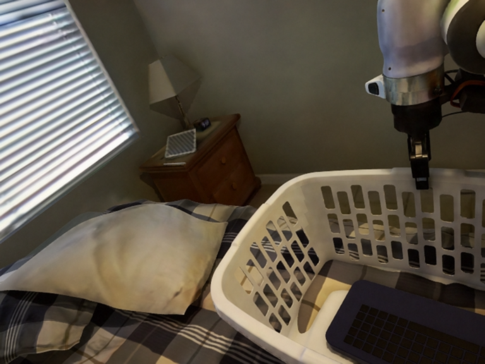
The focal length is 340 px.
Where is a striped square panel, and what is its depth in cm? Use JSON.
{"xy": [185, 146], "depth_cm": 209.2}
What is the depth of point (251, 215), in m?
1.12
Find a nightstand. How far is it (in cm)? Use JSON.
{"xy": [240, 181], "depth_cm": 242.0}
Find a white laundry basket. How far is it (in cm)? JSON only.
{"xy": [299, 200], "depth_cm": 78.1}
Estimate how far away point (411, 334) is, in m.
0.62
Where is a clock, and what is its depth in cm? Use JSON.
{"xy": [201, 122], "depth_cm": 227.6}
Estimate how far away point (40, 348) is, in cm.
86.8
